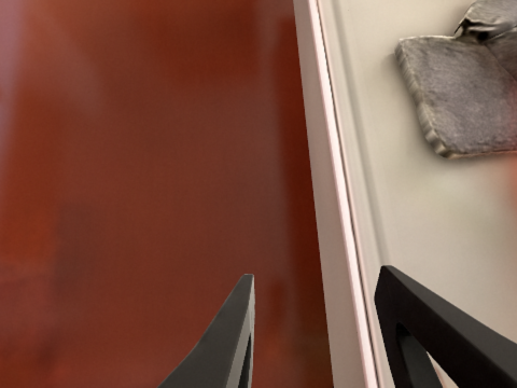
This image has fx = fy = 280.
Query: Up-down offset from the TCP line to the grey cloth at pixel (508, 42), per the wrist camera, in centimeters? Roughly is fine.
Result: In the wrist camera image, the vertical offset of the grey cloth at pixel (508, 42) from the gripper's pointing line is 6 centimeters up.
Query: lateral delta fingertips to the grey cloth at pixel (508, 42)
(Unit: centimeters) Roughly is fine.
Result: Measured left/right from the fingertips, the grey cloth at pixel (508, 42) sits 23 centimeters to the right.
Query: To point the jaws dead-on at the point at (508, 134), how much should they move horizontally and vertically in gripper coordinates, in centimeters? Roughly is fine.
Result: The alignment correction needed for the point at (508, 134) in the end effector's frame is 22 centimeters to the right and 2 centimeters down.
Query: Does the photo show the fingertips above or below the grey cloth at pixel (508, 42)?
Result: In the photo, the fingertips are below the grey cloth at pixel (508, 42).
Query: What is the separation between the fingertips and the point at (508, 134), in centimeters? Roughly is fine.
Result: The distance from the fingertips to the point at (508, 134) is 31 centimeters.
